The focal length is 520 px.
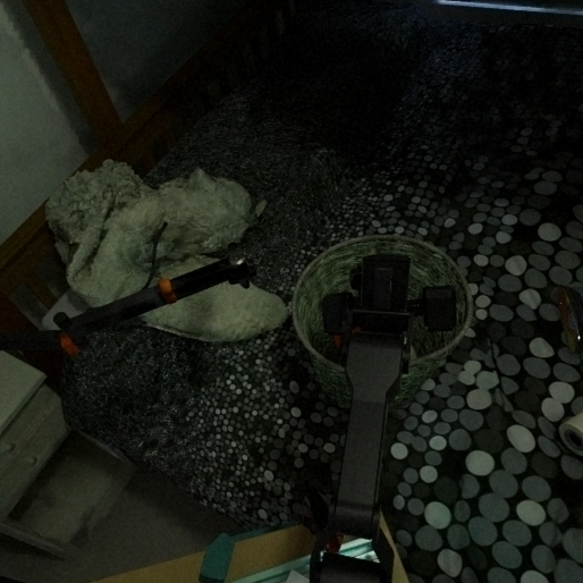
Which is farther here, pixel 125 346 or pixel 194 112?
pixel 194 112

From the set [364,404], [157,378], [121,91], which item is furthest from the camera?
[121,91]

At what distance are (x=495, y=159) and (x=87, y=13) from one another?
45.58 inches

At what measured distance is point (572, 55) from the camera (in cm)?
157.5

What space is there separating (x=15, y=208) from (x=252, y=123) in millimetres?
740

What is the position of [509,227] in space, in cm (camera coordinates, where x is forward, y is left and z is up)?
(121.7, -47.3, 13.6)

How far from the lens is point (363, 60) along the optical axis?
1.703 metres

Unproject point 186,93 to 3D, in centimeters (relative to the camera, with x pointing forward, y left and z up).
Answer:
(159.0, 31.8, 58.5)

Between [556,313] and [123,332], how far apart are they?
925mm

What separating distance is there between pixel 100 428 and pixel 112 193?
58.2 cm

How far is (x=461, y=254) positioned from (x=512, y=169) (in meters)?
0.302

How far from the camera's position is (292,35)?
1.866 m

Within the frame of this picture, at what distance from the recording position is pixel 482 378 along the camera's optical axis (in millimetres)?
1004

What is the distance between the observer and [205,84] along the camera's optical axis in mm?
1653

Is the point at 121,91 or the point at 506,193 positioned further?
the point at 121,91

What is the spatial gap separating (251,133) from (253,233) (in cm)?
44.0

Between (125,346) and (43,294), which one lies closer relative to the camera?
(125,346)

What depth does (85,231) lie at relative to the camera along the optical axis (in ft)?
3.893

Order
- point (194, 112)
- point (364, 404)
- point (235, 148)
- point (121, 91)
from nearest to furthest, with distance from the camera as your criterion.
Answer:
point (364, 404)
point (235, 148)
point (121, 91)
point (194, 112)

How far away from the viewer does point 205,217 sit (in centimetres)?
123.4

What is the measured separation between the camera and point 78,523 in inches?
63.81

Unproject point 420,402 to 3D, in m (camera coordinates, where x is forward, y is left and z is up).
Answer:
(1.003, -0.241, -0.211)

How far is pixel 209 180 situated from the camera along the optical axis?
4.033 ft
